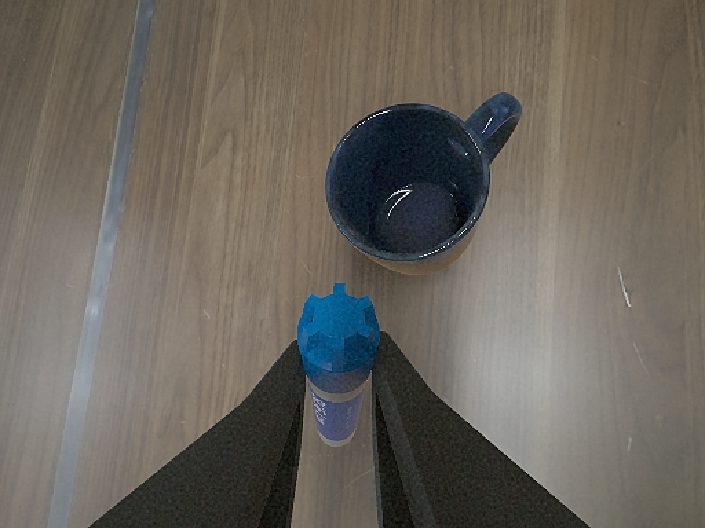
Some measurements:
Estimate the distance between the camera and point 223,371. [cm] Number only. 34.9
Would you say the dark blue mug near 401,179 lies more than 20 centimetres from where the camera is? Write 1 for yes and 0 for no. 1
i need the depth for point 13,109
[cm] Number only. 44.2
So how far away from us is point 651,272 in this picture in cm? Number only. 29.6
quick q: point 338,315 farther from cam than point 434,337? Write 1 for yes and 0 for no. 0
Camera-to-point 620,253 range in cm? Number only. 30.2
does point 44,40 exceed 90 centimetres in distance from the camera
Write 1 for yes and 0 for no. 0
